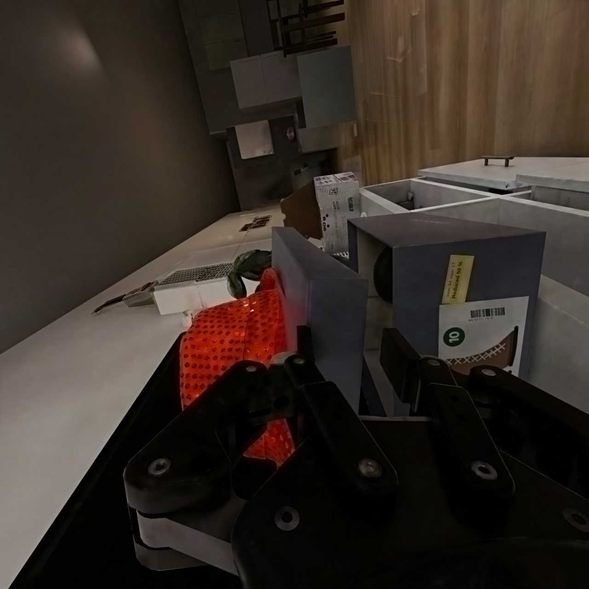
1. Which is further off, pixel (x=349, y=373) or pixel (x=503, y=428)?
pixel (x=349, y=373)
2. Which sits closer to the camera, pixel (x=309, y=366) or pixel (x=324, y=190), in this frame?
pixel (x=309, y=366)
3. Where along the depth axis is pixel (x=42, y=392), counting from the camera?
about 1.230 m
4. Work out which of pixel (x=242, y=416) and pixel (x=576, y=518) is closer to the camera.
pixel (x=576, y=518)
